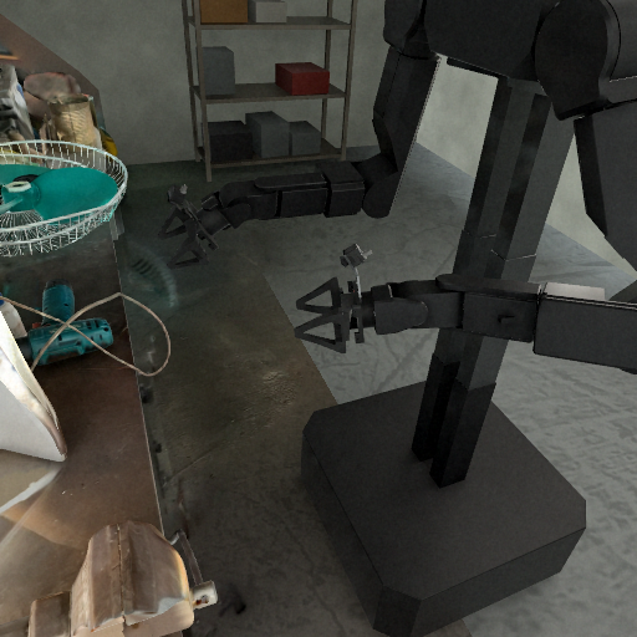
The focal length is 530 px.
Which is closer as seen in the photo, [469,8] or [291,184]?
[469,8]

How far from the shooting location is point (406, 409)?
162.8 cm

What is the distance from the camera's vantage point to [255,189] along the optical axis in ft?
3.498

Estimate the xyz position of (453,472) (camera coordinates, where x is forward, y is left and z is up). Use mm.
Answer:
(1379, -349, -397)

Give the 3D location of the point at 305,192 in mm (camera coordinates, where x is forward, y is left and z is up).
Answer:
(1089, 27, 258)

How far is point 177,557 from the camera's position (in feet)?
1.603

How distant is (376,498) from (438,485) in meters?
0.172

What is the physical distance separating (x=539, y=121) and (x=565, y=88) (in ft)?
0.731

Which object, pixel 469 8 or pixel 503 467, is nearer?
pixel 469 8

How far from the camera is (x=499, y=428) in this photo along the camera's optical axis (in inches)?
62.35

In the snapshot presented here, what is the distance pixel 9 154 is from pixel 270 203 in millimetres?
651

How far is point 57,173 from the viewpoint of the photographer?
3.702 feet

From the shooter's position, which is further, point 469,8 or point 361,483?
point 361,483

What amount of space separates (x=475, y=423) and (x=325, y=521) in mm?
528

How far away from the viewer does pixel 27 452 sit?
65.6 cm

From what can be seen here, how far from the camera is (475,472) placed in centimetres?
144.9

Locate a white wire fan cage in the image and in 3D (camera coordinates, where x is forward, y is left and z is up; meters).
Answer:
(39,239), at (0.961, 0.503, 0.142)

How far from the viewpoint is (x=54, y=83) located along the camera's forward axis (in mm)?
1874

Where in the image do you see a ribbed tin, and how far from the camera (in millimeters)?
(70,125), 1887 millimeters
